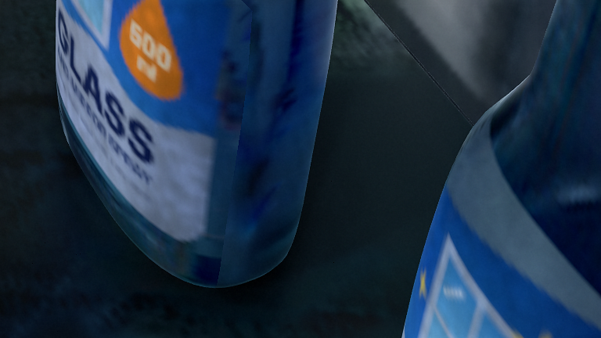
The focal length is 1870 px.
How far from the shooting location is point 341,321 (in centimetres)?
47.5

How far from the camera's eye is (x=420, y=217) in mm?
504

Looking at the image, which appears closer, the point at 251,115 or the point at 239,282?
the point at 251,115

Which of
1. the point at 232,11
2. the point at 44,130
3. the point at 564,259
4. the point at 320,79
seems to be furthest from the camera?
the point at 44,130

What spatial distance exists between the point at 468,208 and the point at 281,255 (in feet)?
0.424

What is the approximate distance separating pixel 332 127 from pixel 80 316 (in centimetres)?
9.9

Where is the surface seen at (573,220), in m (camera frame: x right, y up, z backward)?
(0.047, -0.009, -0.319)

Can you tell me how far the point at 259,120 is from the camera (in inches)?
16.86

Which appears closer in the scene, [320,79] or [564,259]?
[564,259]

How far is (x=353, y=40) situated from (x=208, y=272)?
114 millimetres

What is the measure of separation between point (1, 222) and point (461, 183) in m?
0.171

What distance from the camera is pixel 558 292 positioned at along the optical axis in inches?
12.94

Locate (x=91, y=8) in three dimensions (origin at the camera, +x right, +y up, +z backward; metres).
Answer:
(-0.050, 0.038, -0.445)

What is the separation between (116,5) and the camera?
0.432 metres

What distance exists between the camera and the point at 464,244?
35.5cm

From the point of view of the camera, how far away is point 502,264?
1.123 ft

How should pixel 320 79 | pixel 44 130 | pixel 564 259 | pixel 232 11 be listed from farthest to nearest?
pixel 44 130 > pixel 320 79 > pixel 232 11 > pixel 564 259

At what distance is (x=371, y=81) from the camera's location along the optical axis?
541mm

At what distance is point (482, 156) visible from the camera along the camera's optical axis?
0.345 metres

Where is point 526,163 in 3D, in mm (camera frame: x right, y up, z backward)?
(40, 1, -329)

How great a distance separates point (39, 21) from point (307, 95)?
0.455 ft

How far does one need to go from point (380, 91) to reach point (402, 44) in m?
0.024

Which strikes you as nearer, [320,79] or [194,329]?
[320,79]
